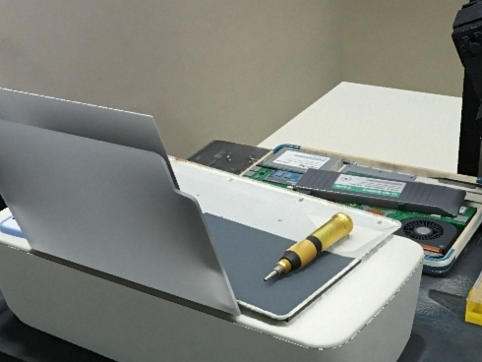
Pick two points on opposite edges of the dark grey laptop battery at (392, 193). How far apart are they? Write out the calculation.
Physical size ~ 21.1 cm
Edges: (298, 180), (462, 203)
Apparent size = sqrt((462 - 298)**2 + (203 - 180)**2) = 166 px
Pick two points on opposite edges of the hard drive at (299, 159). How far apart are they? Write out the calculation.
Physical size ~ 10.1 cm
Edges: (273, 155), (341, 167)
Apparent size = sqrt((341 - 273)**2 + (167 - 155)**2) = 69 px
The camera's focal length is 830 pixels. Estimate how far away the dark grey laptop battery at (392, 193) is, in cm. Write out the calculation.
Depth = focal length * physical size / apparent size = 830 * 21.1 / 166 = 105.5 cm
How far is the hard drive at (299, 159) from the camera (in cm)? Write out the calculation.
Depth = focal length * physical size / apparent size = 830 * 10.1 / 69 = 121.5 cm
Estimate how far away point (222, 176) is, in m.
0.953
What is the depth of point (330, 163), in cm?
118.9
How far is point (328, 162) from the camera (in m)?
1.192
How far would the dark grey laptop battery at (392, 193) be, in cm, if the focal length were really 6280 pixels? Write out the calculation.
Depth = focal length * physical size / apparent size = 6280 * 21.1 / 166 = 798.2 cm
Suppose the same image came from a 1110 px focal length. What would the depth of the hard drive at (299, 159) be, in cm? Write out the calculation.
Depth = focal length * physical size / apparent size = 1110 * 10.1 / 69 = 162.5 cm
